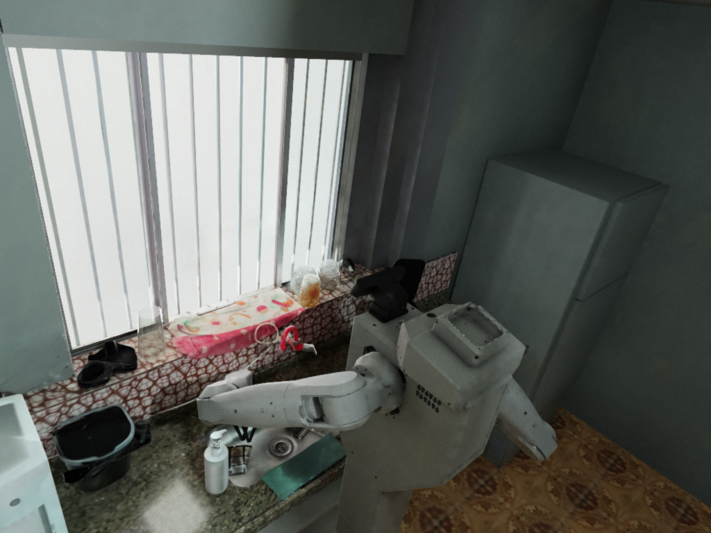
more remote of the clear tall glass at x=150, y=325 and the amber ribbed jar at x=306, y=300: the amber ribbed jar
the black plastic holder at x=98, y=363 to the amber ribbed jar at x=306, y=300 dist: 0.80 m
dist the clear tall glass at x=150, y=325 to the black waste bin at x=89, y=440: 0.38 m
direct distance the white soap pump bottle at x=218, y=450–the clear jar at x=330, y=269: 0.90 m
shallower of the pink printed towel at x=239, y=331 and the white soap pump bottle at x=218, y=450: the white soap pump bottle
